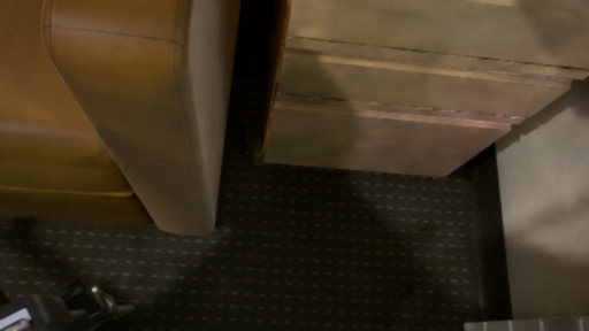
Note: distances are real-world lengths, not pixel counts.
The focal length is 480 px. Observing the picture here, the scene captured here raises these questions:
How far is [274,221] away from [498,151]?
1.612ft

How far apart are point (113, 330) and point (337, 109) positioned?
549mm

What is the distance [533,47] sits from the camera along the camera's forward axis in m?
0.545

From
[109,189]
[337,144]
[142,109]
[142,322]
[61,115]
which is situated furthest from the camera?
[142,322]

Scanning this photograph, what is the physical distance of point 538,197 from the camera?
0.844 m

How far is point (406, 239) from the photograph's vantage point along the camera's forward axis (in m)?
1.026

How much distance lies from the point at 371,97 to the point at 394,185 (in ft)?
1.399

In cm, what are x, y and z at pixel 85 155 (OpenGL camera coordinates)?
(-24.8, 1.2, -56.5)

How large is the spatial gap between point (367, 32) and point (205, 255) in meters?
0.604

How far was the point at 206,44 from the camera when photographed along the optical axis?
19.14 inches

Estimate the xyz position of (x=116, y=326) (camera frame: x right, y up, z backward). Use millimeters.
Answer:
(-314, -286, -841)

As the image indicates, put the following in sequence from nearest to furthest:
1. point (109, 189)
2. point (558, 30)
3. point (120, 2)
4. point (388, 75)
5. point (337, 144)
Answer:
1. point (120, 2)
2. point (558, 30)
3. point (388, 75)
4. point (109, 189)
5. point (337, 144)

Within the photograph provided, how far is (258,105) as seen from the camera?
1.087 meters

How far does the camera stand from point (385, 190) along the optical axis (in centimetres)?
105.7

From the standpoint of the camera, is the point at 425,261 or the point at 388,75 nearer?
the point at 388,75

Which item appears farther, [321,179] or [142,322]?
[321,179]

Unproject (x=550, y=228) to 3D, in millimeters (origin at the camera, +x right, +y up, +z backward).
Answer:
(433, -106, -805)

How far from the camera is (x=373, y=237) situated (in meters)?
1.019

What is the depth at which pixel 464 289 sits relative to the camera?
1006 mm

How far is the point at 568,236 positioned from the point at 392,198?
36.9cm

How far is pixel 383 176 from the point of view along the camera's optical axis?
1.067 m

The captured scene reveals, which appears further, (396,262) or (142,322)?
(396,262)

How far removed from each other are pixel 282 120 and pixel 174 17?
0.426 metres
